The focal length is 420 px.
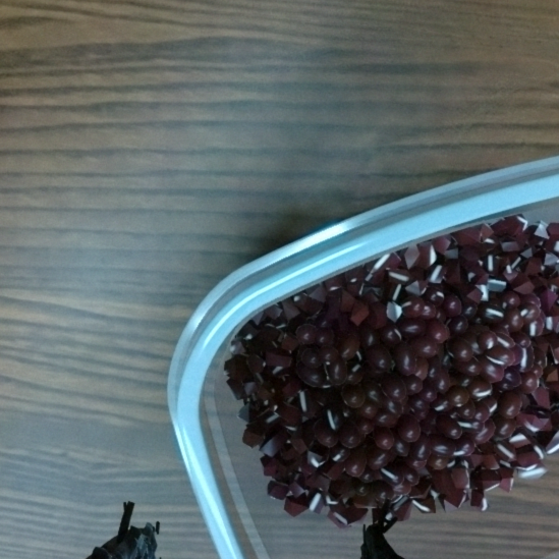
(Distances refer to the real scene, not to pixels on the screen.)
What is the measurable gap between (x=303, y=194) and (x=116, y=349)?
0.107 metres

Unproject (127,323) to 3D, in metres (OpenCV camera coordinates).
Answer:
(-0.068, 0.018, 0.180)

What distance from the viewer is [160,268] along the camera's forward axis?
178 mm

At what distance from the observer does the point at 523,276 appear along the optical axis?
155 mm

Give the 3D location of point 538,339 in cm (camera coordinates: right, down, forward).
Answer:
(9.1, 2.0, 16.4)

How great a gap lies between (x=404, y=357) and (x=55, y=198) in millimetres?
152

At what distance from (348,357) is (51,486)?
0.483 ft

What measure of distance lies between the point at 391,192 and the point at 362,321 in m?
0.067

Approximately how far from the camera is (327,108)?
17.6 centimetres

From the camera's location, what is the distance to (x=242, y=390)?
0.142m

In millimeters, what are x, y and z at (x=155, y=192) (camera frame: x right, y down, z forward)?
(-55, -39, 173)

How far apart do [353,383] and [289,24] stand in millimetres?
147

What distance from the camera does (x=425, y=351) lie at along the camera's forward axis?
14.2 centimetres

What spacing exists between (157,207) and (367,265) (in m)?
0.092

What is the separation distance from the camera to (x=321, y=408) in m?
0.152

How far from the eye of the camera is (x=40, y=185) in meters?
0.166

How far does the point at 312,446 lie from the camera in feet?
0.494

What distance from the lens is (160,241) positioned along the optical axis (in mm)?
176
